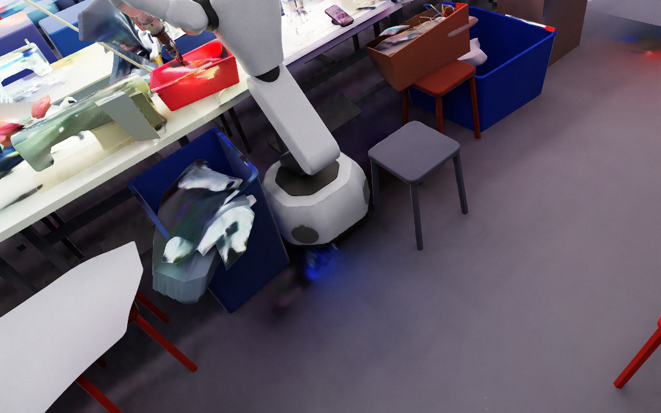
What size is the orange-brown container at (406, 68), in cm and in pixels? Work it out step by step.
True span ≈ 53.7 cm
Edges: (376, 68), (468, 16)
Span in pixels = sqrt((468 - 376)^2 + (68 - 16)^2) = 106 px
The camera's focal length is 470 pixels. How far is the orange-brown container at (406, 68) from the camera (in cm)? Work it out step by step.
Depth = focal length * true span / span in pixels = 470 * 53.7 / 106 = 238.1 cm
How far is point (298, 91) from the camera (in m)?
2.06
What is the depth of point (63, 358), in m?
1.65
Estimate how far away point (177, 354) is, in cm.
198.4
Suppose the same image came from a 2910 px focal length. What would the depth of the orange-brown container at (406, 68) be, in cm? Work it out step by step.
Depth = focal length * true span / span in pixels = 2910 * 53.7 / 106 = 1474.2 cm
